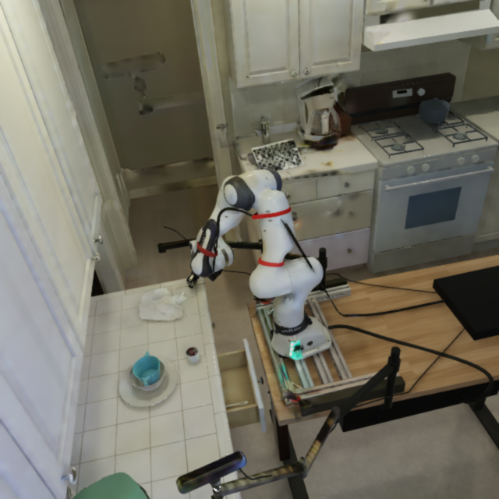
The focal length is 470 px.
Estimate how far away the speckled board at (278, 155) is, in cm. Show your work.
Physical size: about 28.2 cm
Opposite edges: (256, 161), (298, 151)
Size in the image = sqrt((298 - 256)^2 + (161 - 151)^2) = 43 px
Distance from the camera = focal length * physical size / size in the image = 470 * 28.2 / 43 = 308.2 cm
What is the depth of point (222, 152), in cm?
332.2
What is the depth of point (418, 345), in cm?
180.9
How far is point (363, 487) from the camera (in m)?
2.267
